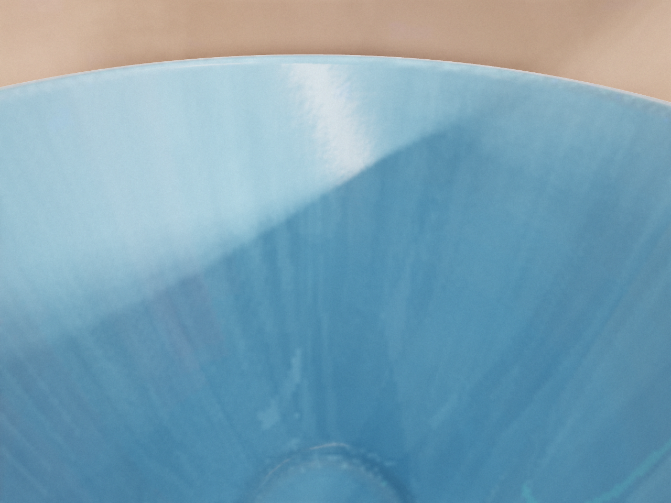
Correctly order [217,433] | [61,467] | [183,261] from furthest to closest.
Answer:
[217,433] → [183,261] → [61,467]

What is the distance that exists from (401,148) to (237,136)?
2.9 cm

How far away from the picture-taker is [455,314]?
3.07 inches

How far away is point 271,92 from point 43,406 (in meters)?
0.055

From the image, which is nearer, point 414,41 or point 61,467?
point 61,467

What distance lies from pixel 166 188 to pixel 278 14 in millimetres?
47

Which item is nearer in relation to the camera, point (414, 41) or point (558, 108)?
point (558, 108)

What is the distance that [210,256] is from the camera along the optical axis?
0.246ft

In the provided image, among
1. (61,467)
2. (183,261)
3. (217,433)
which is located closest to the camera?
(61,467)

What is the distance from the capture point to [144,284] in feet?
0.216

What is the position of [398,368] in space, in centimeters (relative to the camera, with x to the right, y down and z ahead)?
(1.5, 2.8, 9.4)

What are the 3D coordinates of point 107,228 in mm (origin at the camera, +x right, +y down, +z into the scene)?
(-34, -3, 58)

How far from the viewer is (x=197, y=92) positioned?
0.200 ft

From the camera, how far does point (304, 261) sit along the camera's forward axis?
0.279 ft

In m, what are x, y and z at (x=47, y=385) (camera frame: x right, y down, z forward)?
(-0.036, 0.017, 0.049)

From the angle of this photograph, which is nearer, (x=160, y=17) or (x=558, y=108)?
(x=558, y=108)

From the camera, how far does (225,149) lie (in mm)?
67

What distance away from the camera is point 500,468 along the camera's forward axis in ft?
0.234

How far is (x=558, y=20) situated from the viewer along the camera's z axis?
84mm

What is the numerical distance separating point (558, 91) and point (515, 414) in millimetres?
52

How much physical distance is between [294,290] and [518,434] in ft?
0.168

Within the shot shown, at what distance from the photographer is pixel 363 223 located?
3.14 inches

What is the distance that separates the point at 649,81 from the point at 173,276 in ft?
0.372
